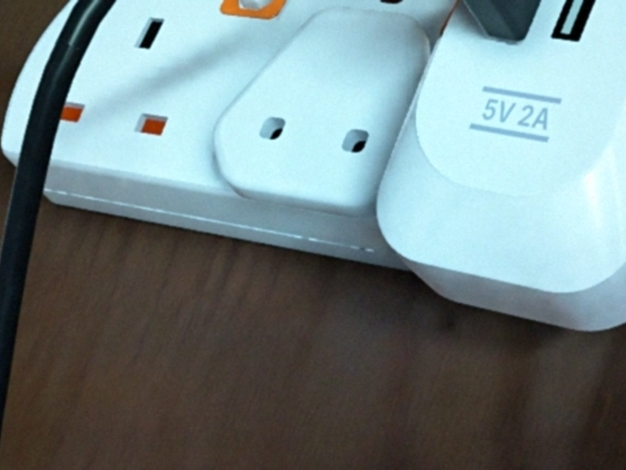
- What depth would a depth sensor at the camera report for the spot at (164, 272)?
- 35.5 cm.
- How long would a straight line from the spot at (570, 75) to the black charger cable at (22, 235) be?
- 9.7 cm.
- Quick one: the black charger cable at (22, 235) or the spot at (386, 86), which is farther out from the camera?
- The spot at (386, 86).
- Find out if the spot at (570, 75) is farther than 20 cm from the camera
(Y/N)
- Y.
